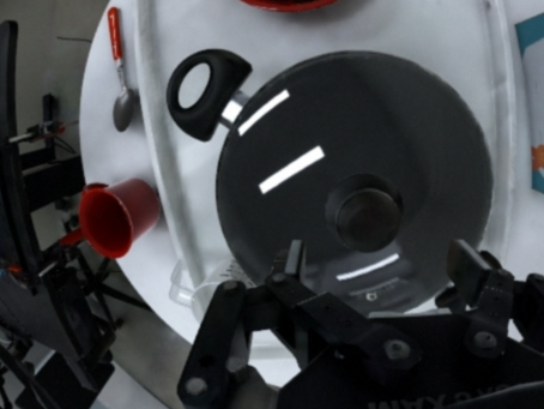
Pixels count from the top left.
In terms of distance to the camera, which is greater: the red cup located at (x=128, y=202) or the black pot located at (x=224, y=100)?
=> red cup
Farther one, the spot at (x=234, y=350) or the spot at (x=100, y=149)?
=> spot at (x=100, y=149)
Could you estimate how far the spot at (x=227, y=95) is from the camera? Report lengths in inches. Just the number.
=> 9.0
